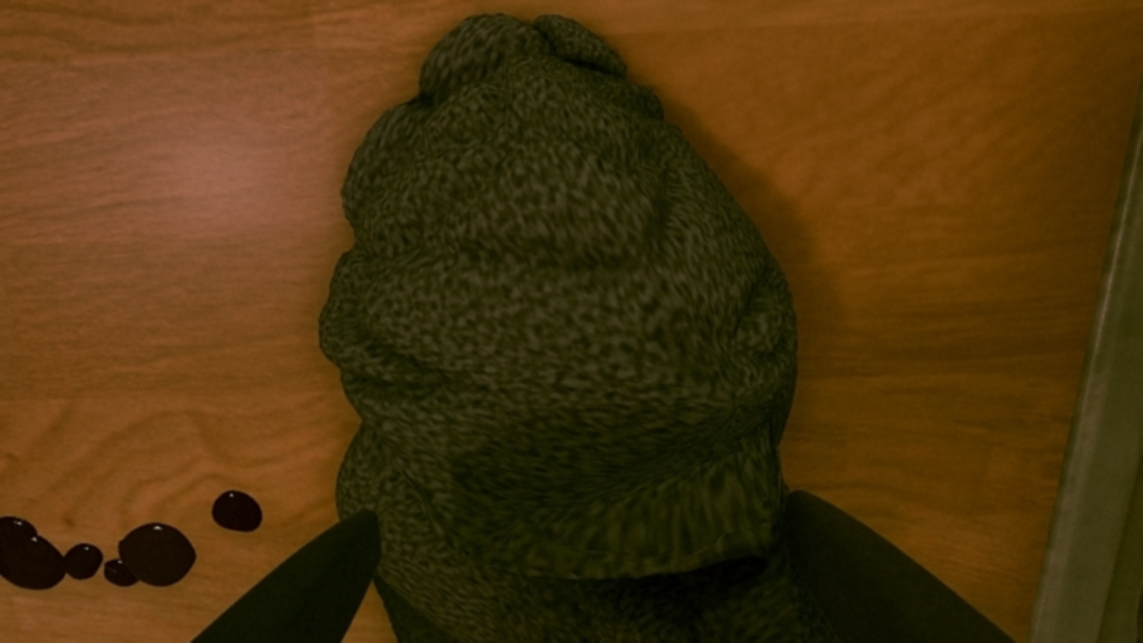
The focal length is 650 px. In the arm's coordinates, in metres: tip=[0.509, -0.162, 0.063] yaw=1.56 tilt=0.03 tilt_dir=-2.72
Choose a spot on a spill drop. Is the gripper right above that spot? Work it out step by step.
Spill drop: at (33, 569)
Spot straight below the gripper: (580, 482)
Offset right in the image ≈ -0.190 m
Offset up in the image ≈ -0.063 m
Image right, in the arm's axes = (cos(yaw), sin(yaw)) = (cos(1.56), sin(1.56)) = (0.011, 1.000)
Image up, in the arm's axes = (-sin(yaw), cos(yaw)) = (-1.000, 0.011)
Move = offset right · image right + offset up · image up = -0.190 · (0.011, 1.000) + (-0.063) · (-1.000, 0.011) = (0.061, -0.191) m
Goal = tip + move = (0.509, -0.162) + (0.061, -0.191) = (0.570, -0.353) m
Distance to move = √(0.061² + (-0.191)²) = 0.201 m
Lined up (within 0.02 m)? 0.201 ≥ 0.02, so no
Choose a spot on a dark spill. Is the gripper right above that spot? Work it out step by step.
Dark spill: at (237, 506)
Spot straight below the gripper: (580, 482)
Offset right in the image ≈ -0.116 m
Offset up in the image ≈ -0.039 m
Image right, in the arm's axes = (cos(yaw), sin(yaw)) = (cos(1.56), sin(1.56)) = (0.011, 1.000)
Image up, in the arm's axes = (-sin(yaw), cos(yaw)) = (-1.000, 0.011)
Move = offset right · image right + offset up · image up = -0.116 · (0.011, 1.000) + (-0.039) · (-1.000, 0.011) = (0.038, -0.116) m
Goal = tip + move = (0.509, -0.162) + (0.038, -0.116) = (0.547, -0.278) m
Distance to move = √(0.038² + (-0.116)²) = 0.122 m
Lined up (within 0.02 m)? 0.122 ≥ 0.02, so no
